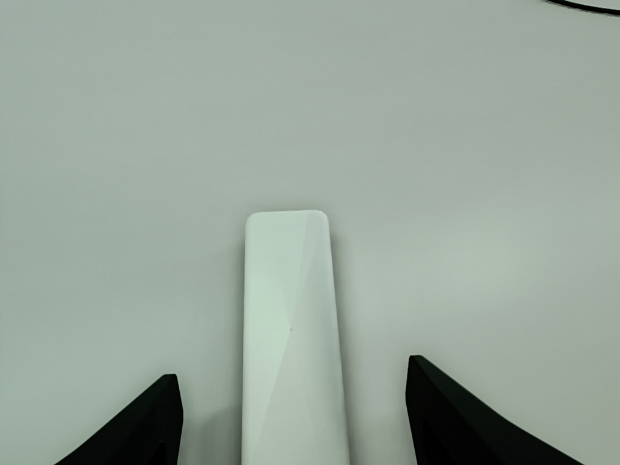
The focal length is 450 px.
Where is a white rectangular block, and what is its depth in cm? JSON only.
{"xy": [300, 336], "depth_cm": 11.7}
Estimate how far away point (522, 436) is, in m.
0.07
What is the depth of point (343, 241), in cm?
14.5
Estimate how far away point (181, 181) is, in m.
0.16
